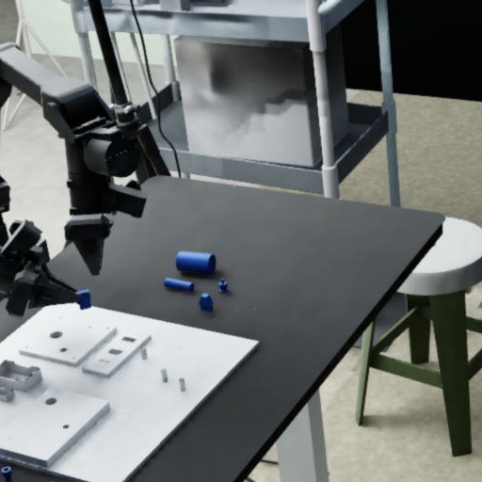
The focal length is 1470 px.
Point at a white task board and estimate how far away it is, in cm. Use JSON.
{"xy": [136, 388], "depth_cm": 213.5}
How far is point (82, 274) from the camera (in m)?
2.465
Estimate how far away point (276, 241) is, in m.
2.493
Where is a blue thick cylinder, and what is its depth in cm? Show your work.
Position in the image: (201, 263)
Endpoints: (176, 260), (215, 264)
Apparent size = √((215 - 176)² + (264 - 260)²) = 39 px
Real size ≈ 6.5 cm
Distance from the camera = focal length × real size / apparent size = 1470 × 6.5 / 39 = 245.0 cm
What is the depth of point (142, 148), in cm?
287.2
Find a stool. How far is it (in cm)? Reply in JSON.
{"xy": [470, 258], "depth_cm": 322.1}
